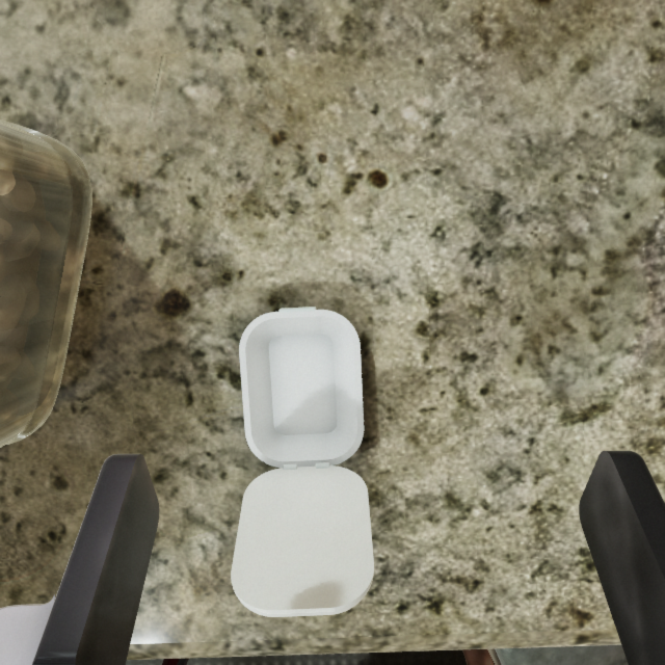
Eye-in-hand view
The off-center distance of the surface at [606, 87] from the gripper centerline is nine centimetres right.
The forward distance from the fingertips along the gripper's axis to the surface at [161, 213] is twelve centimetres.
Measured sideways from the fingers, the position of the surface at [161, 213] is seven centimetres left.
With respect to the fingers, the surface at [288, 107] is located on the left.
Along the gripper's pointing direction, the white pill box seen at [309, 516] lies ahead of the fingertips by three centimetres.
